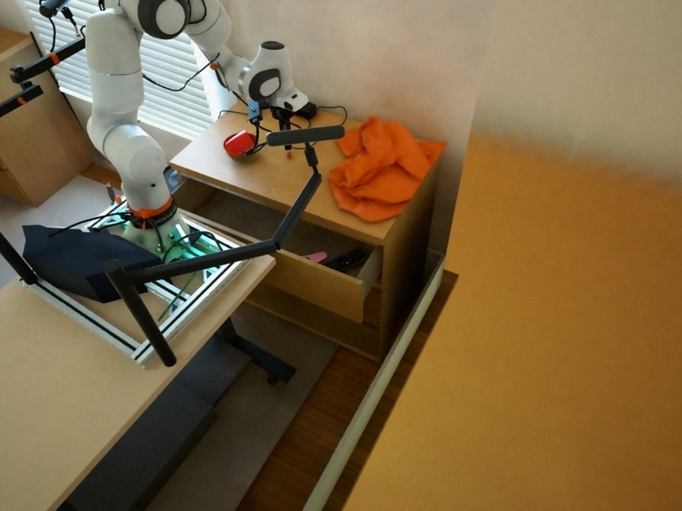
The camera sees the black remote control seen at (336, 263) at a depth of 5.4 ft.
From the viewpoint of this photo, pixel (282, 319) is 7.3 ft away.
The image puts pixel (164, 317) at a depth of 4.4 ft.
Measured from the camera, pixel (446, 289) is 7.5 ft away.
